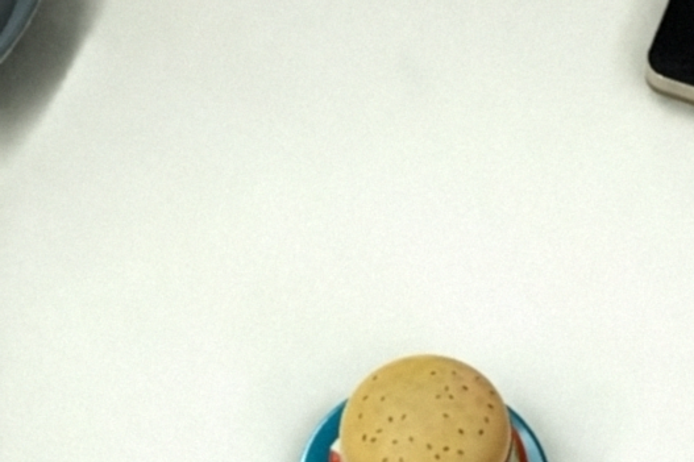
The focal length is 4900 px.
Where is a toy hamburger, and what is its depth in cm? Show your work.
Location: (424, 438)
Edge pixels: (339, 433), (510, 433)
Apparent size = 510 - 339 = 171 px
Physical size ≈ 6.6 cm
Distance = focal length · physical size / apparent size = 4900 · 6.6 / 171 = 189.1 cm
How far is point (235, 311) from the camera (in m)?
1.971
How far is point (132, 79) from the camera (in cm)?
201.6
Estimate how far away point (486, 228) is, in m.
1.993
